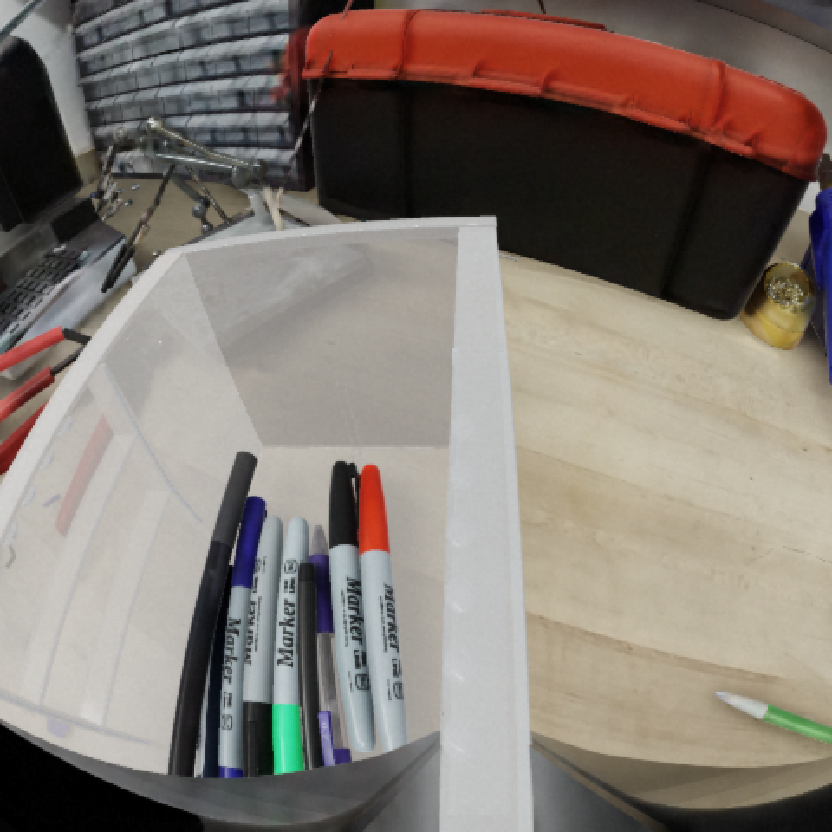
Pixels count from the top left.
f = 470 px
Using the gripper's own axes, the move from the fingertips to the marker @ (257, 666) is 8.6 cm left, 4.6 cm down and 7.0 cm forward.
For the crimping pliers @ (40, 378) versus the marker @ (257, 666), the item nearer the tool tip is the marker.
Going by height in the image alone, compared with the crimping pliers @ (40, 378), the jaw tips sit lower.
